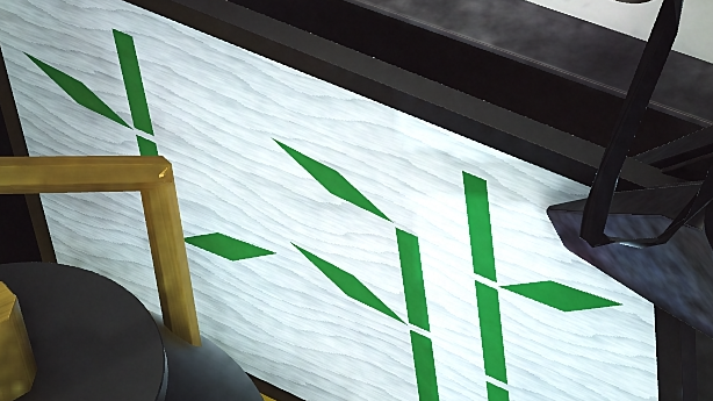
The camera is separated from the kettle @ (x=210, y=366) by 52 centimetres.
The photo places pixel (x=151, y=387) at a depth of 50 centimetres.
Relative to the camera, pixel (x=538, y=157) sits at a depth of 53 centimetres.
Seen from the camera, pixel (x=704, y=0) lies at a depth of 83 centimetres.
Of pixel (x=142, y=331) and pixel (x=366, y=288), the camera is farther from pixel (x=366, y=288).
